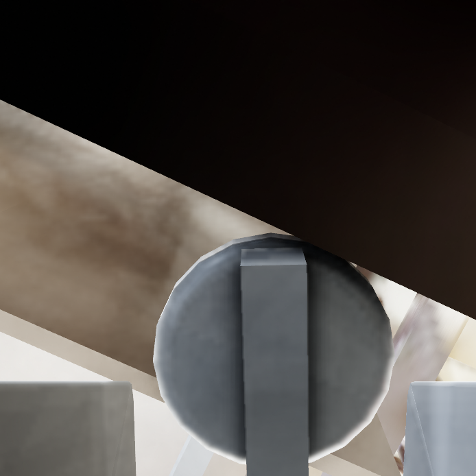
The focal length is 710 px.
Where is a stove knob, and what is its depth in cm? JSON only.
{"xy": [250, 317], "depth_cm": 8.7}
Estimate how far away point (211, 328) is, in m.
0.097
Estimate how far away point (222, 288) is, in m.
0.096
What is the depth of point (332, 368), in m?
0.098
